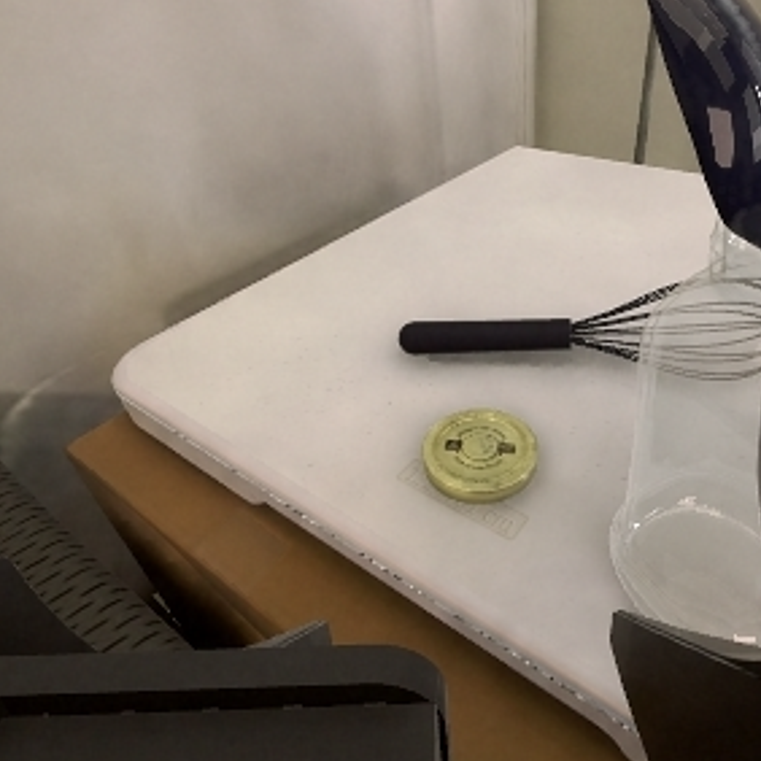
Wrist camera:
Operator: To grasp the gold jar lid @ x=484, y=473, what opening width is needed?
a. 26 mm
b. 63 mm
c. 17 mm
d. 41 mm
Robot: b
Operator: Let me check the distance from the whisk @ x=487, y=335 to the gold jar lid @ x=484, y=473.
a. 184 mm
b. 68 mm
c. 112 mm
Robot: c
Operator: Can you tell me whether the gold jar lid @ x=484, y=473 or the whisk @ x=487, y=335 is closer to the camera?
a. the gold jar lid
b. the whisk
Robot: a
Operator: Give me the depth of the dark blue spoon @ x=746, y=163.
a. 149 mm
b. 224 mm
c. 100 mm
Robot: a
